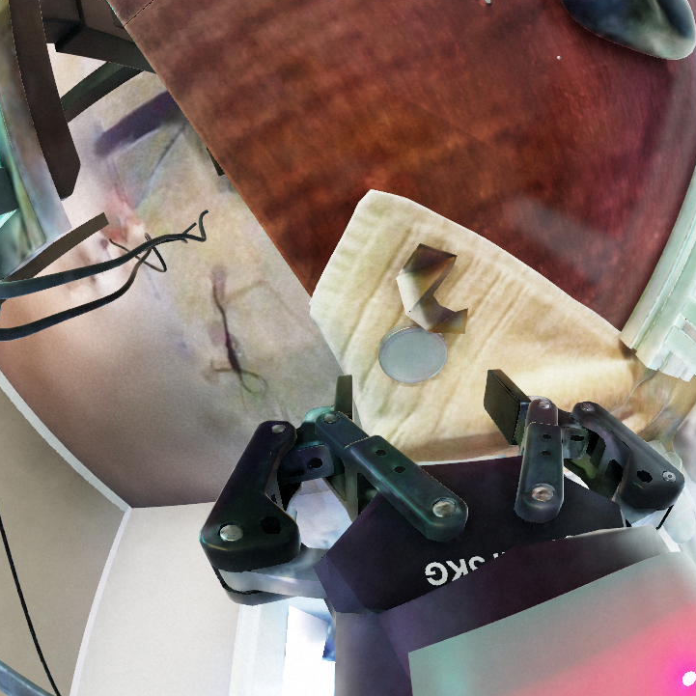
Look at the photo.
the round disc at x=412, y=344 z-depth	7.9 inches
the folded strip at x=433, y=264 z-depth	6.8 inches
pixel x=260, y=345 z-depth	44.7 inches
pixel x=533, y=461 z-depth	3.2 inches
